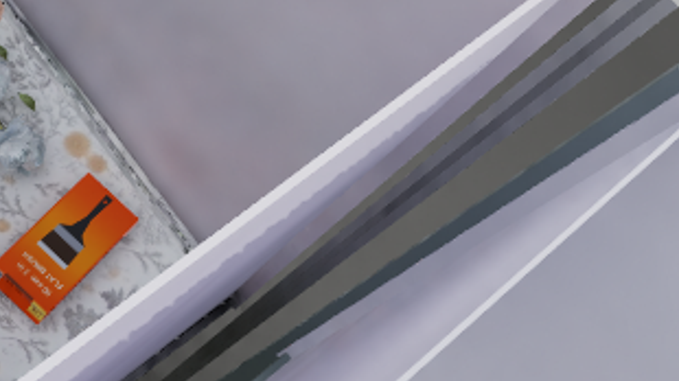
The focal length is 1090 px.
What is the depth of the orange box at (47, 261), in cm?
149.6
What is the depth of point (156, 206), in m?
1.591
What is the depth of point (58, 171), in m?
1.553
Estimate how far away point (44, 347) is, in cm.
145.1
